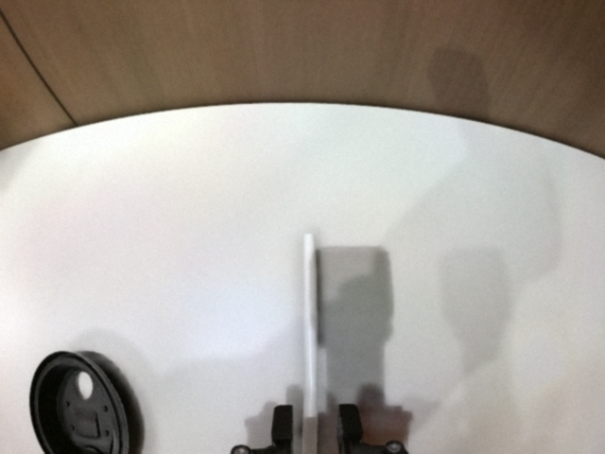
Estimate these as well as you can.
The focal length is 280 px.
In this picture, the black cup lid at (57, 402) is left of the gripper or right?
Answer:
Left.
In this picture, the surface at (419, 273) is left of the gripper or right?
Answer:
Right.
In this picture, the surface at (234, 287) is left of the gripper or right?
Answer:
Left.
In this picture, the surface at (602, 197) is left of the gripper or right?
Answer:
Right.
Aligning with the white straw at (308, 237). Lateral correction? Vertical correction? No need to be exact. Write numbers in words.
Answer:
Left zero centimetres / up seven centimetres.
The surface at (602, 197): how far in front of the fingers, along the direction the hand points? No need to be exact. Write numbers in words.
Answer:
Ten centimetres.
